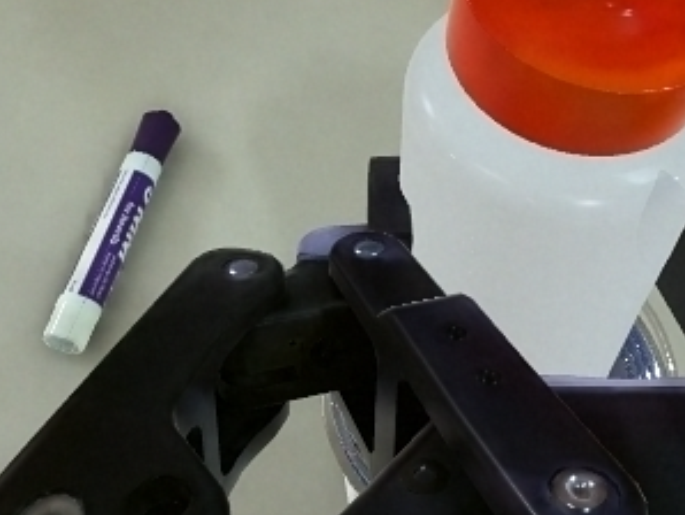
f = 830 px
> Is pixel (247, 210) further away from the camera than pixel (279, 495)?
yes
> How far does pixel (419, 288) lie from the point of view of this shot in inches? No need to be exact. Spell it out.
four inches
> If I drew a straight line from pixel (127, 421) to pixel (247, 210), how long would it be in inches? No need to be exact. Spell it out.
eleven inches
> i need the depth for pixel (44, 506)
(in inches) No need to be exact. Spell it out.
three inches
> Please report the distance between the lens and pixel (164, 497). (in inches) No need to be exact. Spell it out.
three inches
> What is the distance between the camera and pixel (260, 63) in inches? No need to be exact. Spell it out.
seventeen inches
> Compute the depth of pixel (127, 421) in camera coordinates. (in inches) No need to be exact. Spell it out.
four inches
